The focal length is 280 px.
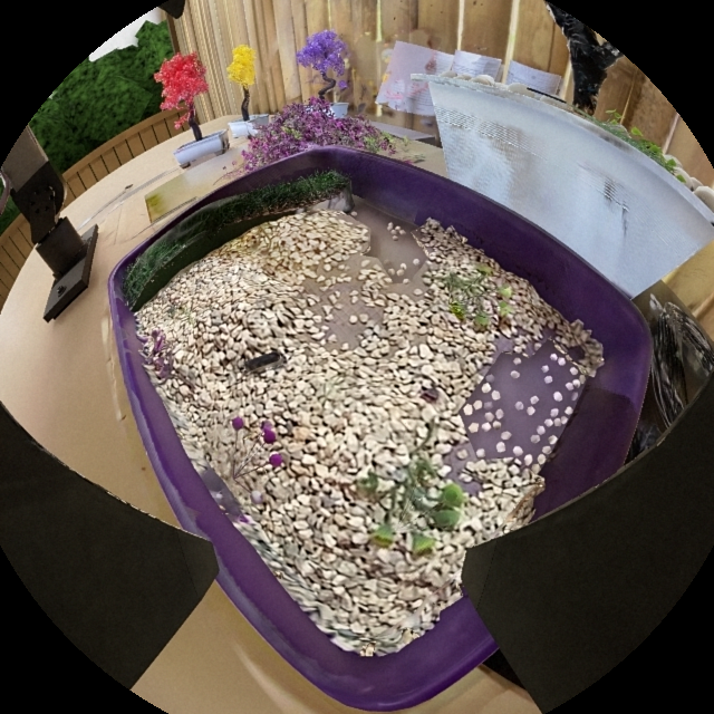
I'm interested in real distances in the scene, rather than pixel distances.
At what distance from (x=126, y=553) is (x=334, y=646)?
0.083m

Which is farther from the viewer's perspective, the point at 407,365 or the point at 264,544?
the point at 407,365

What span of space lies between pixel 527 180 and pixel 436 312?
0.433 feet

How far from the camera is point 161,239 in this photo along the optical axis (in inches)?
6.05

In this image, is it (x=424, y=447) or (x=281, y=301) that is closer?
(x=424, y=447)

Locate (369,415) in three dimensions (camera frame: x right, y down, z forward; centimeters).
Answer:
(0.5, 2.3, 10.9)

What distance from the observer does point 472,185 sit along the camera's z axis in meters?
0.192

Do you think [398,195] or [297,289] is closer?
[297,289]

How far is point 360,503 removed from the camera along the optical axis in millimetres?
92

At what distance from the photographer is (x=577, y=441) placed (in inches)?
3.76

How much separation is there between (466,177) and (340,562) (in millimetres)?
271

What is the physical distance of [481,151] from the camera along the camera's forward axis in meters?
0.156

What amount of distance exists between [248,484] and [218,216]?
0.552 feet

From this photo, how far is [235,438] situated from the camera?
107mm

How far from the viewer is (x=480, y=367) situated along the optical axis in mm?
127

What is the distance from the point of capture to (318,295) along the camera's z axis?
157mm

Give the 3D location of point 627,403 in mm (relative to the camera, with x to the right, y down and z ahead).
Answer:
(120, 20, 80)
